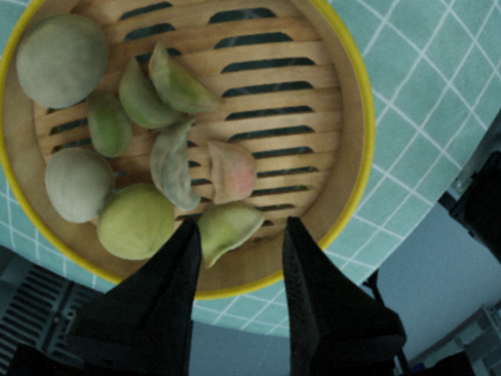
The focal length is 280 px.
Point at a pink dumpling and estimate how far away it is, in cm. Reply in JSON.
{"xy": [227, 157], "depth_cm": 15.4}
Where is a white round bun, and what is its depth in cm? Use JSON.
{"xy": [76, 192], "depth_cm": 13.2}
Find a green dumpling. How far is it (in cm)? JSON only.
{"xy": [104, 138], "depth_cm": 14.2}
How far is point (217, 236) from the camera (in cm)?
17.2
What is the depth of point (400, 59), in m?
0.16
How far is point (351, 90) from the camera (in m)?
0.13
